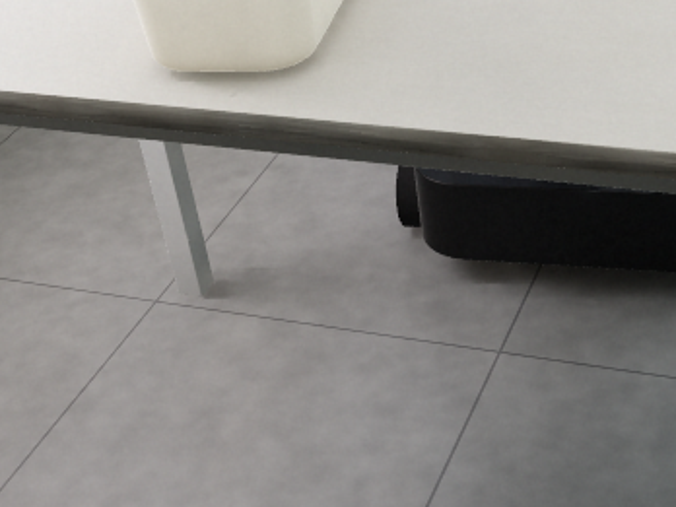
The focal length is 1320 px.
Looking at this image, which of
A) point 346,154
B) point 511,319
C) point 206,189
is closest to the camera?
point 346,154

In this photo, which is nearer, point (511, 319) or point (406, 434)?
point (406, 434)

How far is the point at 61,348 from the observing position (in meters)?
2.158

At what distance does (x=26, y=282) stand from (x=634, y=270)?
104.0 centimetres

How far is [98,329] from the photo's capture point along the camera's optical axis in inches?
86.11

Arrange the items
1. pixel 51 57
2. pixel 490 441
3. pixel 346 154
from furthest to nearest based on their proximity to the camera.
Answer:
pixel 490 441 > pixel 51 57 > pixel 346 154

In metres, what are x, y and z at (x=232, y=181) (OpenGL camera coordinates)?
(-0.199, 0.136, -2.515)

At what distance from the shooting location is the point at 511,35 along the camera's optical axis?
3.884 ft

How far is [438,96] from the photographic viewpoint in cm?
110.9

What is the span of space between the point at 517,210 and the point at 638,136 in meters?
1.016

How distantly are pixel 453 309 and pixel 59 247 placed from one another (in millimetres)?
756

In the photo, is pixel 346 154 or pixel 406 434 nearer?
pixel 346 154

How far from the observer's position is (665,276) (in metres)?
2.086

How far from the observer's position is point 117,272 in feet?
7.594

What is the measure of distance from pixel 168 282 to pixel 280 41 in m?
1.156

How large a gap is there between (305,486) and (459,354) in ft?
1.102

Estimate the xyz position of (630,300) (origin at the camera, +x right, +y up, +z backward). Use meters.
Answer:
(0.459, -0.074, -2.050)

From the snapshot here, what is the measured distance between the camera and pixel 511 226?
2.047m

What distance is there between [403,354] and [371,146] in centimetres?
95.7

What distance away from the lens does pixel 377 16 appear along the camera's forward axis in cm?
125.5

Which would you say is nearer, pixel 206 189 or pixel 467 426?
pixel 467 426

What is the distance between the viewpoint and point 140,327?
2.175 meters

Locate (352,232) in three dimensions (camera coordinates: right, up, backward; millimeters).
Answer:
(26, 37, -2317)
